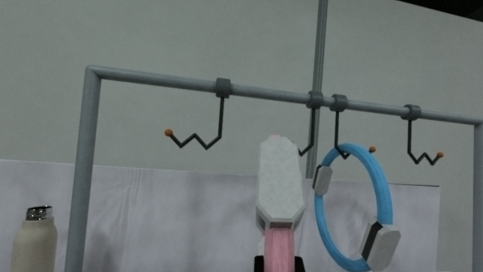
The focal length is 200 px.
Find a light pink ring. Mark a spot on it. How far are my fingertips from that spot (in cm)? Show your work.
Where the fingertips would meet: at (277, 261), depth ≈ 16.6 cm
Light pink ring: at (279, 202), depth ≈ 15.3 cm
Ahead = object depth - fingertip depth = 15.3 - 16.6 = -1.3 cm
Right of the fingertips ≈ 0.1 cm
Down from the fingertips ≈ -5.2 cm
Distance = sqrt(ahead^2 + right^2 + down^2) = sqrt((-1.3)^2 + 0.1^2 + (-5.2)^2) = 5.4 cm
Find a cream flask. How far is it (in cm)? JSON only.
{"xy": [23, 270], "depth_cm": 41.8}
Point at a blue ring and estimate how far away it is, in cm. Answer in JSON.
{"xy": [380, 236], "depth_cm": 33.1}
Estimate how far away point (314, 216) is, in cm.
70.0
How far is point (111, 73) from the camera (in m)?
0.37
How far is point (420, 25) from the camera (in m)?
1.10
